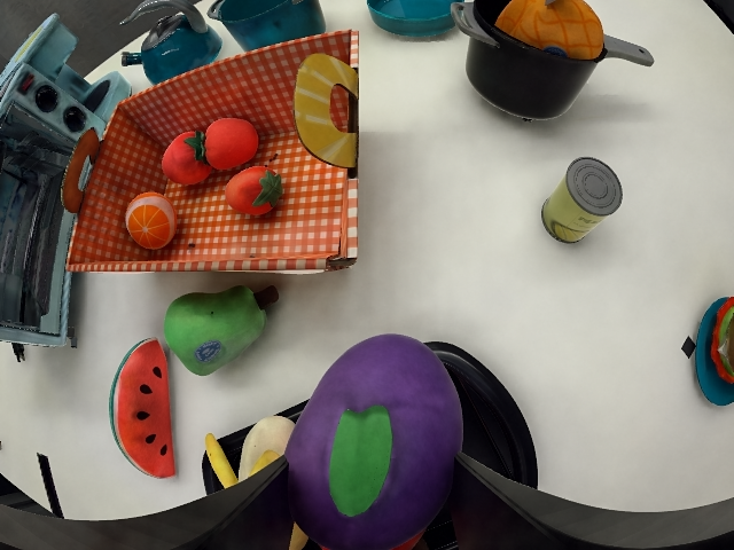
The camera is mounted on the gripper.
### How far does the plush watermelon at 143,361 lie from the point of view of this shot?
0.249 m

### Estimate how far the point at 499,272 lies from the plush watermelon at 143,361 in the physical scene.
0.310 m

### Can you tell how far the green plush pear at 220,316 is from the camera?
0.227 m

### depth from camera for the black pot at 523,72
0.201 m

### Estimate depth: the purple plush vegetable at 357,494.
0.074 m

